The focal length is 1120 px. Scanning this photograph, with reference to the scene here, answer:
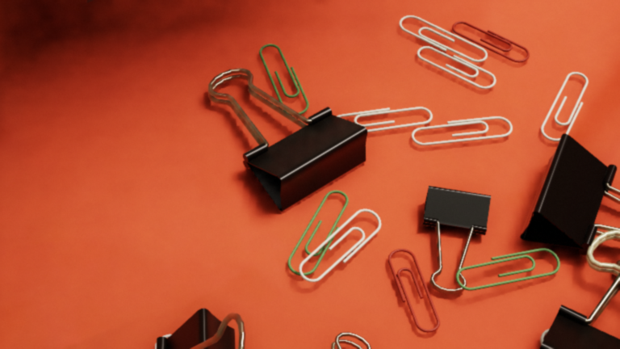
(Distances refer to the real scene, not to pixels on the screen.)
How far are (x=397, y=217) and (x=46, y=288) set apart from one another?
0.324 feet

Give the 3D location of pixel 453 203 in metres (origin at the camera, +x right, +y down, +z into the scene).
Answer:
(0.040, 0.008, 0.314)

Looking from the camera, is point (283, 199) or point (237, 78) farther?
point (237, 78)

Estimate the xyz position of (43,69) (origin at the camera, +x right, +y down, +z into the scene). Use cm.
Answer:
(-8.3, -3.3, 34.8)

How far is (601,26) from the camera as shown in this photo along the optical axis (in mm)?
373

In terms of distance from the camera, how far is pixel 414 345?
0.957ft

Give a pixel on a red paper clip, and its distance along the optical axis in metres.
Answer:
(492, 33), 0.366 metres

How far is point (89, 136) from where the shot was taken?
0.33 metres

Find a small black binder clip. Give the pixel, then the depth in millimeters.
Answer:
(458, 212), 313 millimeters

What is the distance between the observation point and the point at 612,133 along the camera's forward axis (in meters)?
0.34

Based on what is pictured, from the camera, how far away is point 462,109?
34.6 cm

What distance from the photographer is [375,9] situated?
1.223ft

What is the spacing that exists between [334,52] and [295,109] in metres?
0.03

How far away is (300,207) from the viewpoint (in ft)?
1.04

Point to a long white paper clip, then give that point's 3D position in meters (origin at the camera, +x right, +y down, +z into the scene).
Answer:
(475, 121), at (0.050, -0.016, 0.340)

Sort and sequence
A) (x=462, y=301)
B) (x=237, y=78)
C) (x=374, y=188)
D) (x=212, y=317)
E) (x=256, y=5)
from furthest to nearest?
(x=256, y=5)
(x=237, y=78)
(x=374, y=188)
(x=462, y=301)
(x=212, y=317)

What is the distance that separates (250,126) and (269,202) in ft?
0.08

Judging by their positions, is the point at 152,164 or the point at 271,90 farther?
the point at 271,90

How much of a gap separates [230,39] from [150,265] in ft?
0.30

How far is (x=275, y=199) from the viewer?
318mm
